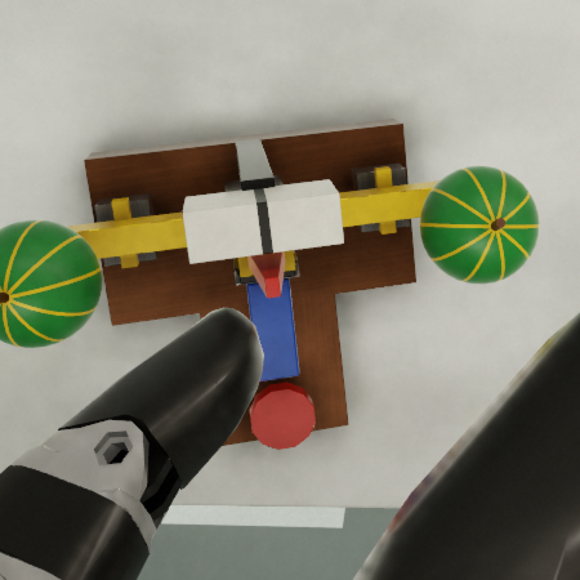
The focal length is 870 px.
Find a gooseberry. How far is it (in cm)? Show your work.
Position in the image: (486, 236)
Opposite edges: (420, 224), (539, 224)
Size in the image = 539 - 420 = 119 px
Real size ≈ 3.9 cm
Distance from the camera = focal length × real size / size in the image = 870 × 3.9 / 119 = 28.5 cm
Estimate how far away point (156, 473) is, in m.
0.102
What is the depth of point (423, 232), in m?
0.288
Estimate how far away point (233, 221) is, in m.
0.243
